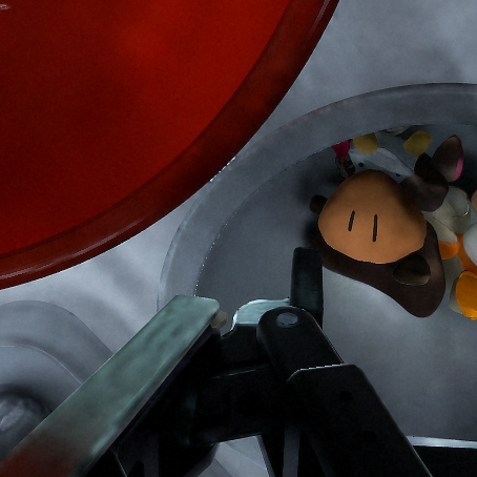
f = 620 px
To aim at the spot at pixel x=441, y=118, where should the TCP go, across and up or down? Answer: right: 0.9 cm / up: 4.4 cm
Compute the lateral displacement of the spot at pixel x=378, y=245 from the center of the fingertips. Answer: left: 0.3 cm
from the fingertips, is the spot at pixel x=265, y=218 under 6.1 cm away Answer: no
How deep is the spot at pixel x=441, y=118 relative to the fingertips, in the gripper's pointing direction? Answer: about 0.8 cm
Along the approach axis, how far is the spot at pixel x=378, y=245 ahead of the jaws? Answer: about 3.6 cm
